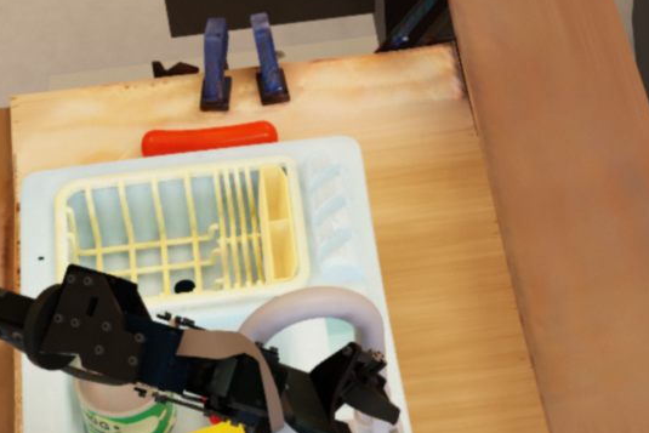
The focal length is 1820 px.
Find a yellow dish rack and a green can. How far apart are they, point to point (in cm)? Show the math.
Yellow dish rack: pixel (271, 233), depth ≈ 134.3 cm
Green can: pixel (149, 429), depth ≈ 127.0 cm
Difference across the image ≈ 16.1 cm
Depth difference = 134.3 - 127.0 = 7.3 cm
Total distance = √(difference across the image² + depth difference²) = √(16.1² + 7.3²) = 17.7 cm
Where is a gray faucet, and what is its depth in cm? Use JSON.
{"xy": [302, 301], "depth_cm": 106.3}
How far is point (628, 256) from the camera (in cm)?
129.4
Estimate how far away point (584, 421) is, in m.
1.21
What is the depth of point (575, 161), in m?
1.35
